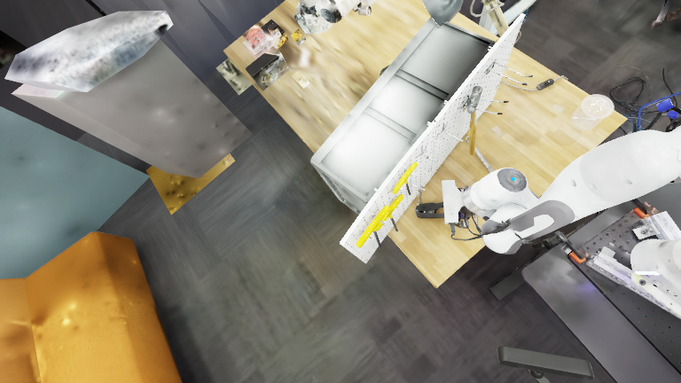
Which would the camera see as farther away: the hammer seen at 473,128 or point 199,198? Point 199,198
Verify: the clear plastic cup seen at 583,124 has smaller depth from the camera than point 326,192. Yes
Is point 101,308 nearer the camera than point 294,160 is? Yes
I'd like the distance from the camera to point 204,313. 6.5 ft
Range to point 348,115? 2.9 ft
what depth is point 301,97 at 4.7 ft
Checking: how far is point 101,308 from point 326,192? 4.6 ft
